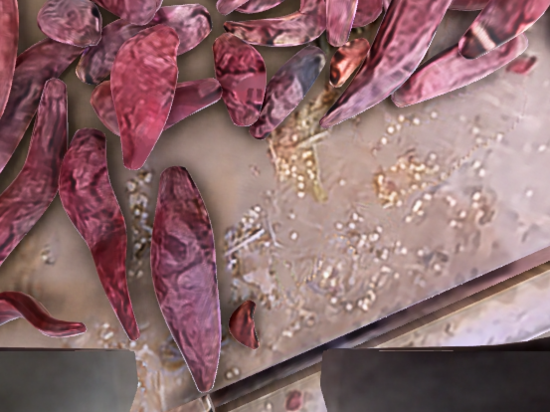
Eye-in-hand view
Taking its longest dimension, the big purple chili at (194, 274) measures about 12.3cm.
To grasp the big purple chili at (194, 274), the gripper must open about 3.6cm.
For the red chili at (144, 90), the width is 3.2cm.
